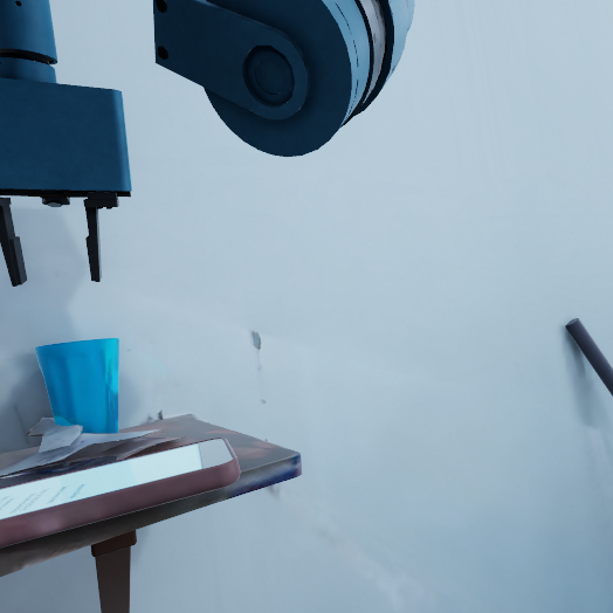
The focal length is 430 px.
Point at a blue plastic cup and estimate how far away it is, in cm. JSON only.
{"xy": [68, 378], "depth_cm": 39.1}
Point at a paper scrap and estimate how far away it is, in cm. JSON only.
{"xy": [52, 432], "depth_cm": 38.6}
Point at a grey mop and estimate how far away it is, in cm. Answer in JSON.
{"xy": [585, 337], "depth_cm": 86.6}
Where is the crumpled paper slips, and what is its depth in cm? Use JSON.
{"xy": [83, 441], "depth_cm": 37.0}
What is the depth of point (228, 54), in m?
0.184
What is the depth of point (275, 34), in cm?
17.2
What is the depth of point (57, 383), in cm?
39.1
